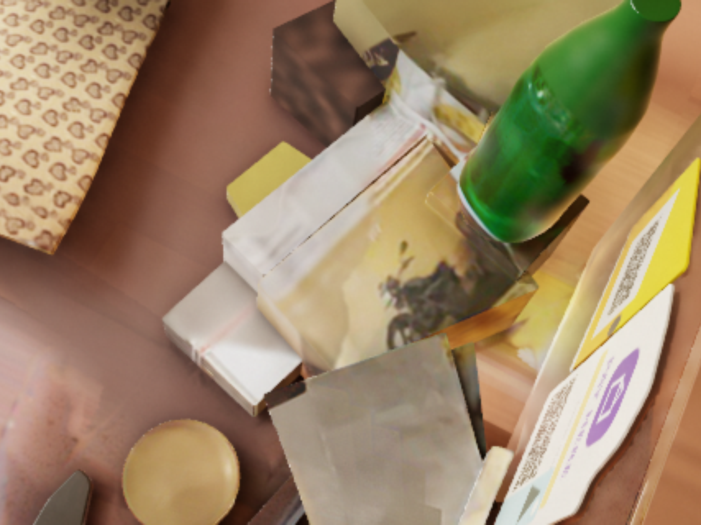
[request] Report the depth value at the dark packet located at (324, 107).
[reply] Approx. 792 mm
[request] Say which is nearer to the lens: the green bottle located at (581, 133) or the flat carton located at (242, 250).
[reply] The green bottle
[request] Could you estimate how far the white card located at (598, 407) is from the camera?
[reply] Approx. 473 mm
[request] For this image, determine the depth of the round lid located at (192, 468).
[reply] Approx. 711 mm
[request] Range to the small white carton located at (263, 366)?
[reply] Approx. 729 mm
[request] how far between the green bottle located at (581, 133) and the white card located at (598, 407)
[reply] Approx. 171 mm
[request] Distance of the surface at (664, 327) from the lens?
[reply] Approx. 422 mm
